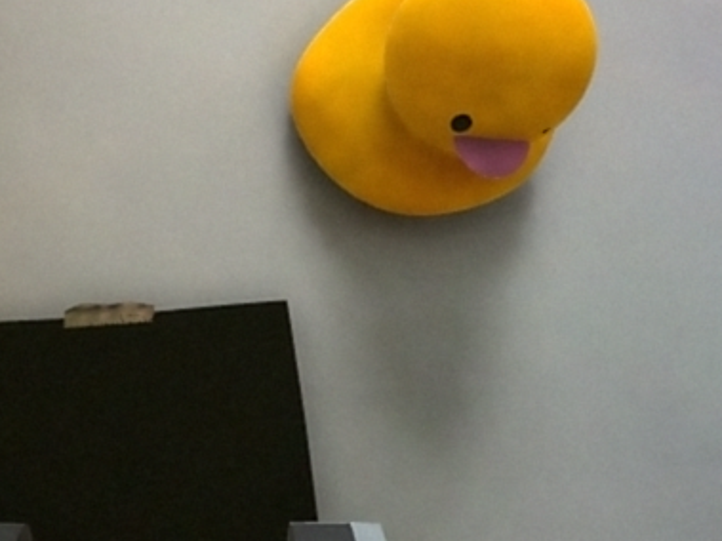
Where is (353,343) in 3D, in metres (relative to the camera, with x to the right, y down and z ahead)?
(-0.006, 0.019, 0.157)

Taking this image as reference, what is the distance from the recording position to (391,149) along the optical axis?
150 millimetres

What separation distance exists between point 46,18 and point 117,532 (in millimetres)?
148

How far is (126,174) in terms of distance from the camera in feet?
0.498

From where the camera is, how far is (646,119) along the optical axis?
0.671 ft

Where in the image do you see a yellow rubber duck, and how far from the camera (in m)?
(406,75), 0.129 m

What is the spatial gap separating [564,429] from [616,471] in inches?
0.59

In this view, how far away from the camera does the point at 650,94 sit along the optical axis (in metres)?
0.208

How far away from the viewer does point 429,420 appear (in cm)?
15.7

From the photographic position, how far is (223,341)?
14.3cm

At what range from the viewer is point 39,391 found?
12.5 centimetres

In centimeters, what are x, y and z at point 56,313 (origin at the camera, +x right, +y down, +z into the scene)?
(-8.1, 1.2, 13.6)

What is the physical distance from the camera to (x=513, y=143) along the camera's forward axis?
0.439 feet
